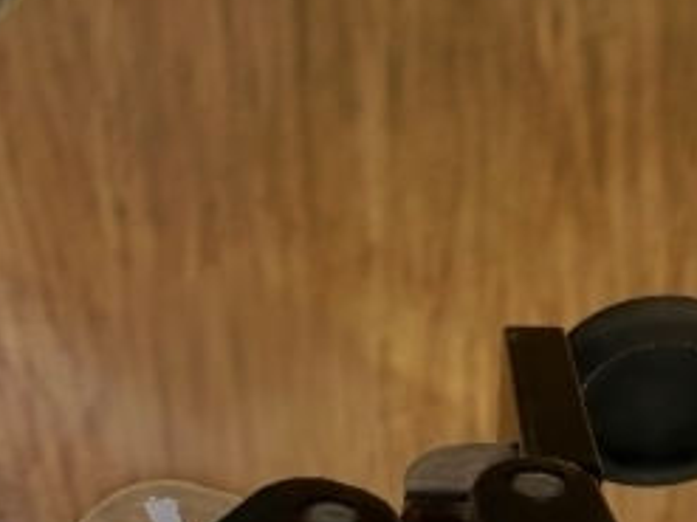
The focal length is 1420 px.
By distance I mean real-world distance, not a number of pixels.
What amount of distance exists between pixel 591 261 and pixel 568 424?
0.201 metres

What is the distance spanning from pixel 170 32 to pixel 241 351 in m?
0.085

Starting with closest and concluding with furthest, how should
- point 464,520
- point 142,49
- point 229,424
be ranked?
point 464,520
point 142,49
point 229,424

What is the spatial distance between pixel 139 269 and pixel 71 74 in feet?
0.169

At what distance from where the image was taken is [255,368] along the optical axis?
358 mm

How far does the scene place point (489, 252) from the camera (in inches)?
13.31

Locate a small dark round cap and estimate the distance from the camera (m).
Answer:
(681,382), 0.166 m

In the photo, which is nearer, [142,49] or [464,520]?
[464,520]

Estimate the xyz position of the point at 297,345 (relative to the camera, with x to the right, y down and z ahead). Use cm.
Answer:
(-1.3, 2.1, 35.4)

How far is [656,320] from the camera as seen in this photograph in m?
0.158

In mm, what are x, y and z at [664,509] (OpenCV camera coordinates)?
(85, 67, 378)

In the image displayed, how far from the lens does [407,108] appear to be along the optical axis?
1.047 ft

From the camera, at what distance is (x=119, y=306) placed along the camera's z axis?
1.145 feet

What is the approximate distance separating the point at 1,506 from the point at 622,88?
0.655 feet

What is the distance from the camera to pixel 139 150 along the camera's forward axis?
32.7 centimetres

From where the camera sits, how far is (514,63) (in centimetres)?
31.3

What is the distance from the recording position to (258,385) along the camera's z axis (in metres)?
0.360
